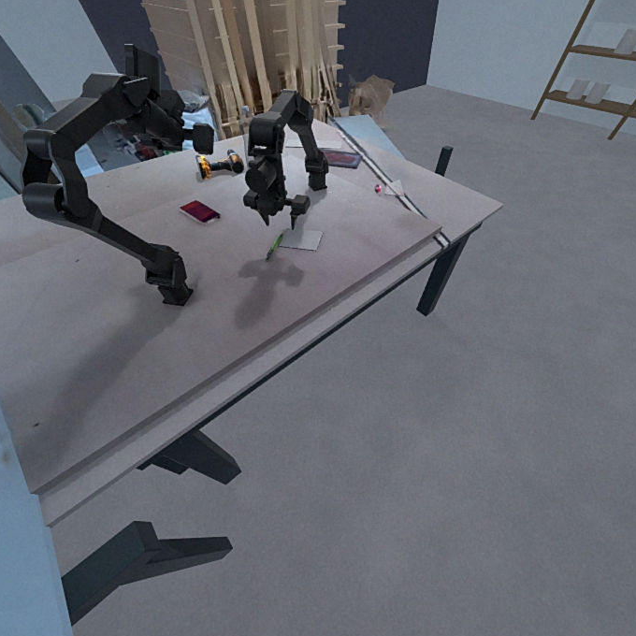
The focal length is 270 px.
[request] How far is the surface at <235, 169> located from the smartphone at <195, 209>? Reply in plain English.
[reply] I'd say 38.3 cm.
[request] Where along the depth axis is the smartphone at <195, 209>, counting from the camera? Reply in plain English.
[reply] Close to 108.2 cm.
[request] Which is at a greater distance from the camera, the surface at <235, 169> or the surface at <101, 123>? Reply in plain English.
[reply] My answer is the surface at <235, 169>.
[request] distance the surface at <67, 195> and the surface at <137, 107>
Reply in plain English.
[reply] My estimate is 24.8 cm.
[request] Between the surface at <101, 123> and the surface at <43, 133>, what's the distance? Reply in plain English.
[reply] The distance is about 10.3 cm.
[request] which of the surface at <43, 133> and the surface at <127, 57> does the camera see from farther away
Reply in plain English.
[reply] The surface at <127, 57> sits farther back.
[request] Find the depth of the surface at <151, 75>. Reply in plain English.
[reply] 58.4 cm, roughly.
